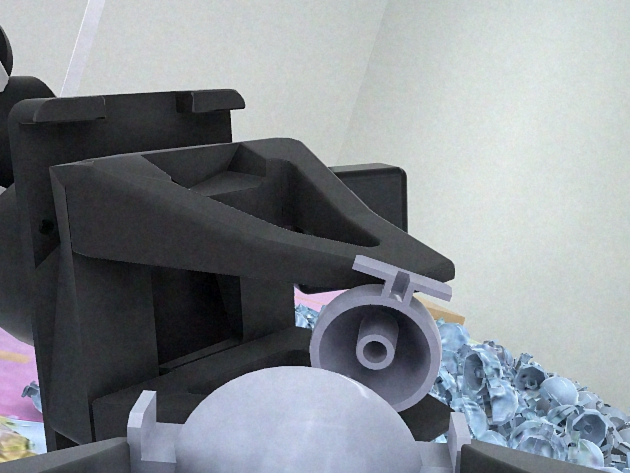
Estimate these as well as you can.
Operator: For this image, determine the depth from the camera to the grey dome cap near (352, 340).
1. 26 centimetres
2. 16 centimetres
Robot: 2
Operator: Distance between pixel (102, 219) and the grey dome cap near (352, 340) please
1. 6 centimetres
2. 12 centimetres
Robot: 1
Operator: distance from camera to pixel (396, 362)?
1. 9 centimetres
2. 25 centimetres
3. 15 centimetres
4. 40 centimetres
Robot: 3
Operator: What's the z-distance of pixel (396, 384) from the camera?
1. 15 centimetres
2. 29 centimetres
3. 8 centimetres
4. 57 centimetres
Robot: 1
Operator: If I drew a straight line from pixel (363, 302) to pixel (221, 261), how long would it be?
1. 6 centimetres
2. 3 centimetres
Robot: 2
